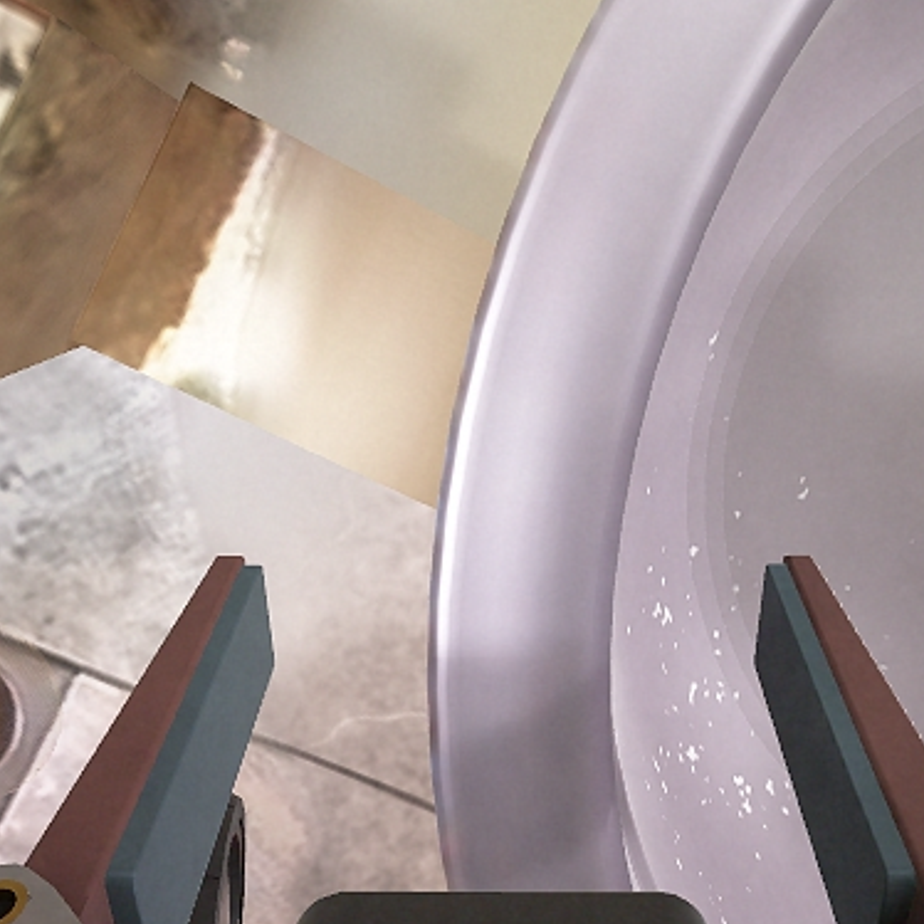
Please say if the spot at pixel (665, 774) is on the left or right of the tool.
A) right
B) left
Answer: A) right
You're looking through the wrist camera. How would you move to aim straight at the spot at pixel (791, 828)?
A) left by 3.1 inches / up by 5.4 inches
B) left by 3.1 inches / down by 5.4 inches
C) right by 3.1 inches / down by 5.4 inches
D) right by 3.1 inches / up by 5.4 inches
Answer: C) right by 3.1 inches / down by 5.4 inches
How much left-right adjustment before the fingers are lined up with the spot at pixel (796, 82)?
A) left by 2.6 inches
B) right by 2.6 inches
Answer: B) right by 2.6 inches
How far to go forward till I'm level with the spot at pixel (665, 774)?
A) 3.2 inches
B) 2.0 inches
C) 4.9 inches
D) 7.7 inches
Answer: B) 2.0 inches
would 2.3 inches of forward travel leave the gripper short of the spot at pixel (796, 82)
A) Yes
B) No
Answer: A) Yes
What's the camera's distance to the spot at pixel (791, 828)?
A) 51.1 inches
B) 11.9 inches
C) 24.6 inches
Answer: B) 11.9 inches
